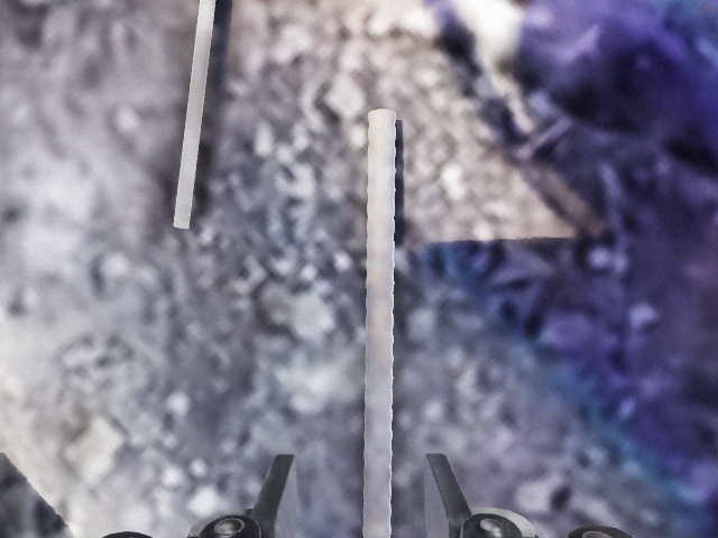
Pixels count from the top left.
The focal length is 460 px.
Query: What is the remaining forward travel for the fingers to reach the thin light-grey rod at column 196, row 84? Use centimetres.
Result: 1.0 centimetres
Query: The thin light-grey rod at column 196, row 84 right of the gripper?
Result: Nope
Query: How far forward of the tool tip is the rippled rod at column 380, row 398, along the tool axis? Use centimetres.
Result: 0.6 centimetres
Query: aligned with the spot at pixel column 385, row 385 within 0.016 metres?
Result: Nope
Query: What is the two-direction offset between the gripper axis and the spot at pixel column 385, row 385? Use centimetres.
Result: Right 0.8 centimetres / up 2.8 centimetres
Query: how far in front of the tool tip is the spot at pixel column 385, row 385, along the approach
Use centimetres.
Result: 0.6 centimetres
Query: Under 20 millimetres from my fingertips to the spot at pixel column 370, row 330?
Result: Nope
